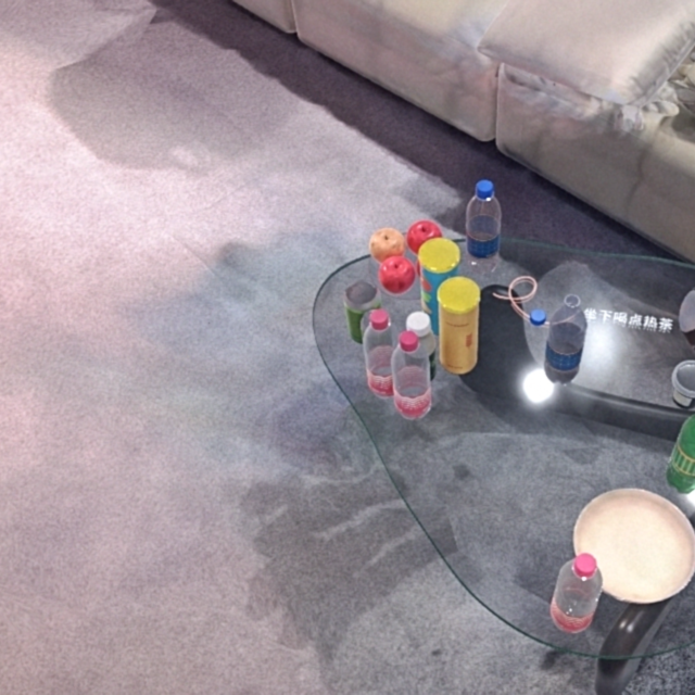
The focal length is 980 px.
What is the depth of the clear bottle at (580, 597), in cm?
138.1
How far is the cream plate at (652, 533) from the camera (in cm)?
153.0
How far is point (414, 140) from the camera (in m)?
2.655
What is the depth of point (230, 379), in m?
2.258
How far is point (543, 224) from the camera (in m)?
2.464
